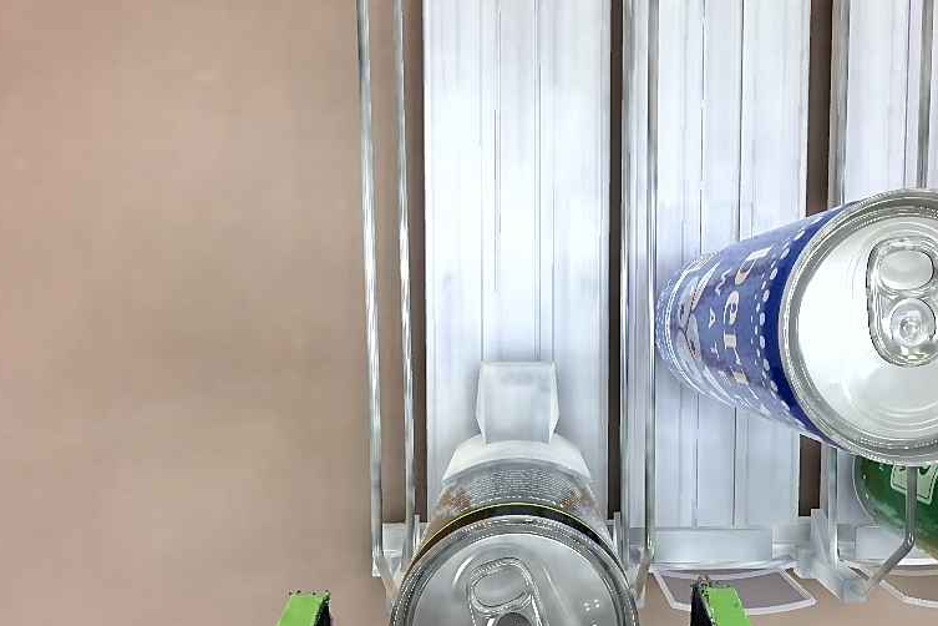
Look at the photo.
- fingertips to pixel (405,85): 19.3 cm
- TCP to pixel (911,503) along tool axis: 4.1 cm
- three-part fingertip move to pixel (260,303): 9.4 cm left, 3.6 cm up and 13.1 cm forward
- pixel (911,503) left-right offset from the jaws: 10.8 cm right
